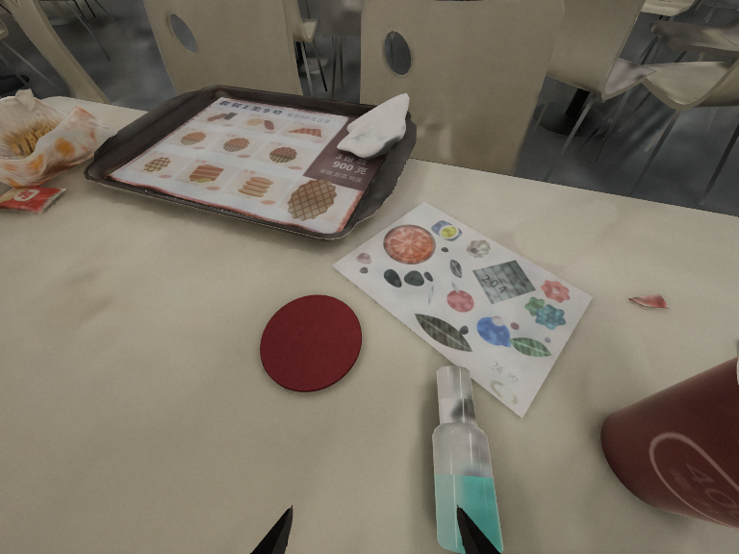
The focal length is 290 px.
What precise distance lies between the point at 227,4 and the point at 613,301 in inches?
33.97

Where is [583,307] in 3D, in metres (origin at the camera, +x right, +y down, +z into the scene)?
(0.200, 0.028, 0.268)

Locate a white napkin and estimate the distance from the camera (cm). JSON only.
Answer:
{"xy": [392, 113], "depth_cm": 40.7}

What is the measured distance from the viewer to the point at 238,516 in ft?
0.634

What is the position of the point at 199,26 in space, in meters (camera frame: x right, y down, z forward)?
(-0.380, -0.560, 0.642)

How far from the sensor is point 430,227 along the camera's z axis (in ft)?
1.093

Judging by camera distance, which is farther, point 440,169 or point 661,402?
point 440,169

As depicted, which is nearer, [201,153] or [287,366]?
[287,366]

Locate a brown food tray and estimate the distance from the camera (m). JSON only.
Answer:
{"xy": [155, 128], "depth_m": 0.464}

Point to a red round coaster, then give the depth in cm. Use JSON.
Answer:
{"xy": [312, 349], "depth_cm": 25.3}

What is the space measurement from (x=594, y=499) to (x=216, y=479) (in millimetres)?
260

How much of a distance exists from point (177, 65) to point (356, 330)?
2.781 feet

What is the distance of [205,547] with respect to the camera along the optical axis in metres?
0.185

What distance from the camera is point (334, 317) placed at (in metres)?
0.270

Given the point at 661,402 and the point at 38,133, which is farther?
the point at 38,133

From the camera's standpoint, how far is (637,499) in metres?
0.190

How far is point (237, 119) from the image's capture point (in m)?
0.489

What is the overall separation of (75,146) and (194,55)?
428 millimetres

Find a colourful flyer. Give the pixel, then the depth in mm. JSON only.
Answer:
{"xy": [440, 280], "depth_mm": 291}

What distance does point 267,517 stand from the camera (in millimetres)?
192

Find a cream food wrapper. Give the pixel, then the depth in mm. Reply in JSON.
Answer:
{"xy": [85, 133], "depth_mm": 409}

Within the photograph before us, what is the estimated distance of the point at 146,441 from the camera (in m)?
0.221
